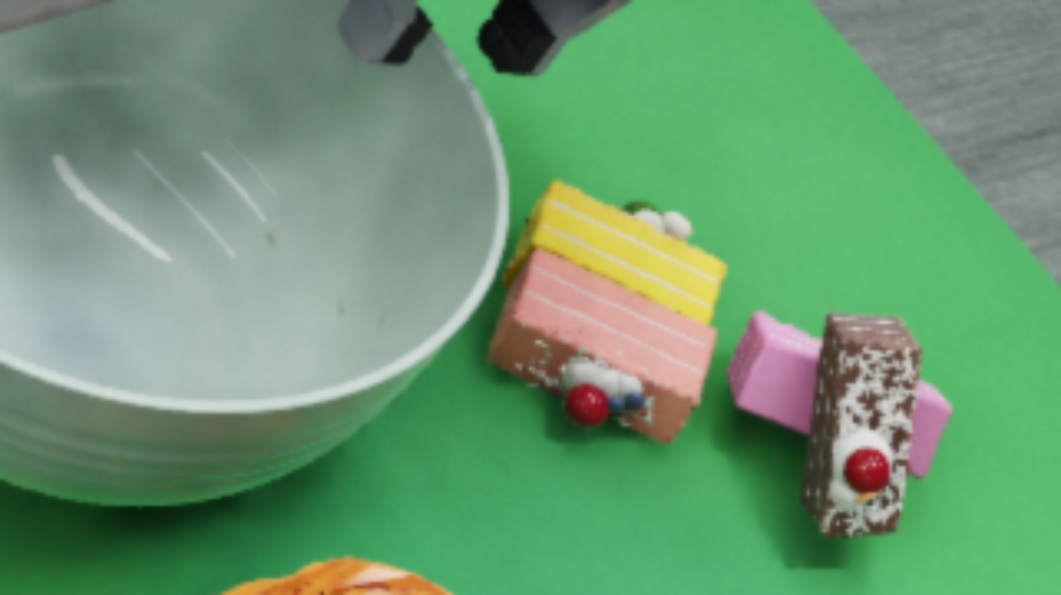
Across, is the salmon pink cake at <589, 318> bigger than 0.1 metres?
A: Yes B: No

B: No

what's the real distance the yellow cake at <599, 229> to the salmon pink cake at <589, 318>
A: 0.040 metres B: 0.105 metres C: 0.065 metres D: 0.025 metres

A: 0.040 metres

